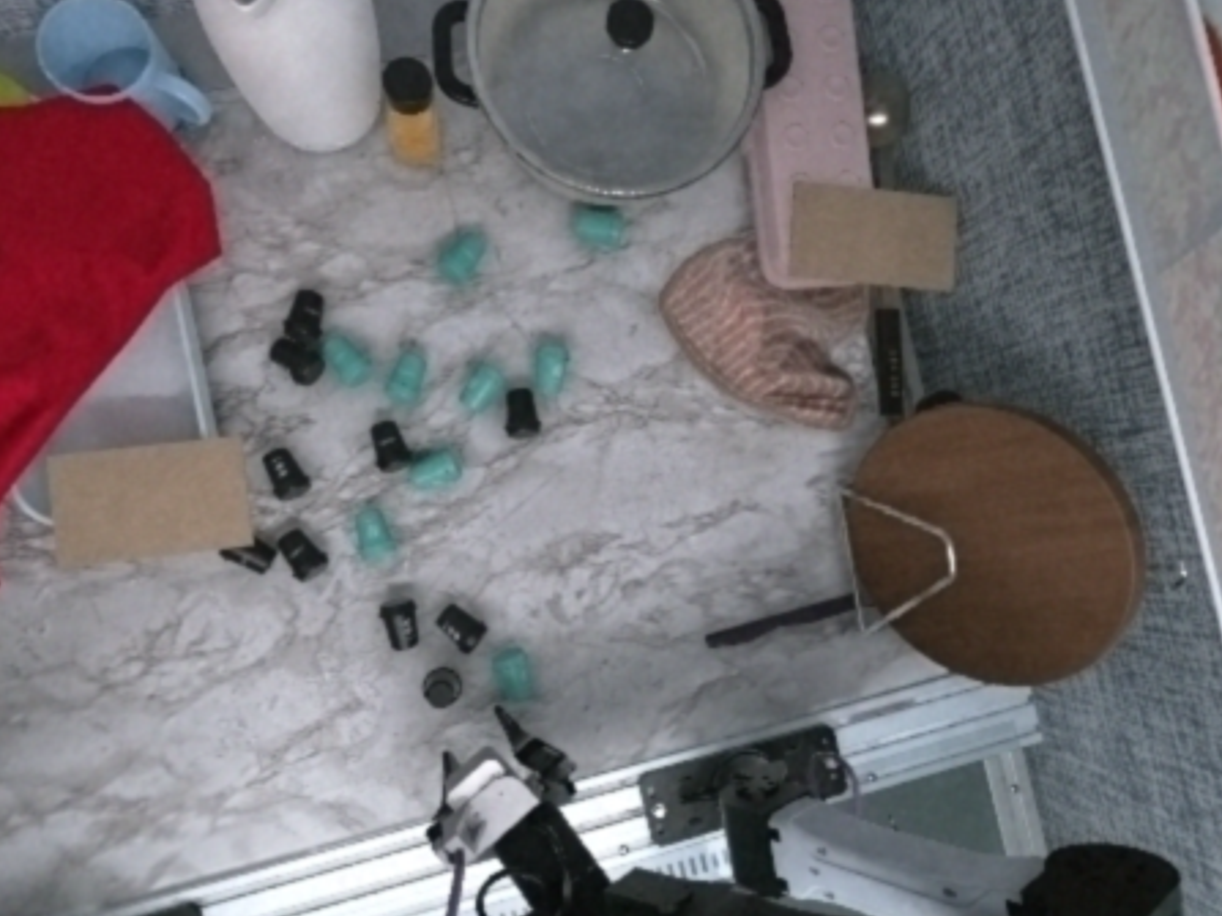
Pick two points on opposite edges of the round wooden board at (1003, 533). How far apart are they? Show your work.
True span ≈ 24.0 cm
Opposite edges: (966, 402), (1046, 683)
Apparent span = sqrt((1046 - 966)^2 + (683 - 402)^2) = 292 px
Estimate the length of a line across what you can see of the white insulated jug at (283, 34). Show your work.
True span ≈ 12.5 cm
Opposite edges: (216, 53), (374, 11)
Apparent span = sqrt((374 - 216)^2 + (53 - 11)^2) = 163 px
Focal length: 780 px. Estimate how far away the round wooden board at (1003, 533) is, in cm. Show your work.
Depth = focal length * true span / apparent span = 780 * 24.0 / 292 = 64.1 cm
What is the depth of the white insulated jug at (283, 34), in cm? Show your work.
Depth = focal length * true span / apparent span = 780 * 12.5 / 163 = 59.8 cm
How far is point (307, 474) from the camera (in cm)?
73.1
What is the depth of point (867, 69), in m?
0.84
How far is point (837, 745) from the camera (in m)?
0.77
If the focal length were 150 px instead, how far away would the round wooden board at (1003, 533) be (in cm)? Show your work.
Depth = focal length * true span / apparent span = 150 * 24.0 / 292 = 12.3 cm
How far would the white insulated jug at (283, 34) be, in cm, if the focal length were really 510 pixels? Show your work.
Depth = focal length * true span / apparent span = 510 * 12.5 / 163 = 39.1 cm
